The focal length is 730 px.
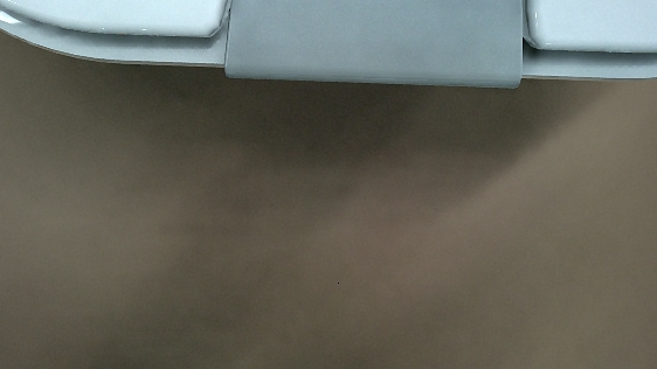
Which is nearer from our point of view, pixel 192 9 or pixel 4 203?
pixel 192 9

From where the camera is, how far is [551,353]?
1.158ft

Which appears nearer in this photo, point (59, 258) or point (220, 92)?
point (220, 92)

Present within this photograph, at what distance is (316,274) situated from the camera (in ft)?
1.120

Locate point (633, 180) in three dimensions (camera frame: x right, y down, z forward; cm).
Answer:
(13.7, -0.2, 32.9)

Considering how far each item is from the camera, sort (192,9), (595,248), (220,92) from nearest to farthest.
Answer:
(192,9) → (220,92) → (595,248)

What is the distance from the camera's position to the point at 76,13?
6.07 inches

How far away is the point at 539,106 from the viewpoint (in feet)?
1.049

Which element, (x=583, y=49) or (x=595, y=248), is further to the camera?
(x=595, y=248)

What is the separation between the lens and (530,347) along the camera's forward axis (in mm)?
352

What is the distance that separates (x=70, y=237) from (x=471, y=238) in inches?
7.34

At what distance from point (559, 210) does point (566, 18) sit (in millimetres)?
192

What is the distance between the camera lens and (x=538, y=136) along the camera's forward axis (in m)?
0.323

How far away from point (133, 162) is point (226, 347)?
100 millimetres

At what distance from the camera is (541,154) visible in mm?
326

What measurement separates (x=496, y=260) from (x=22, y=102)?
226mm

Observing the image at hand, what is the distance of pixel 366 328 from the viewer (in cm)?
34.9

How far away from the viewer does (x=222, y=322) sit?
0.348 metres

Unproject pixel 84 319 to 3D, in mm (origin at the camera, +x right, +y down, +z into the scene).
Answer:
(-118, 65, 348)

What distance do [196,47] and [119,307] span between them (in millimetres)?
214

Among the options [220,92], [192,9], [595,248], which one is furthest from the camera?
[595,248]

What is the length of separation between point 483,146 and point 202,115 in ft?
0.412

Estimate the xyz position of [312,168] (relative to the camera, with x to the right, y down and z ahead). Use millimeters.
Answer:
(-7, -7, 327)
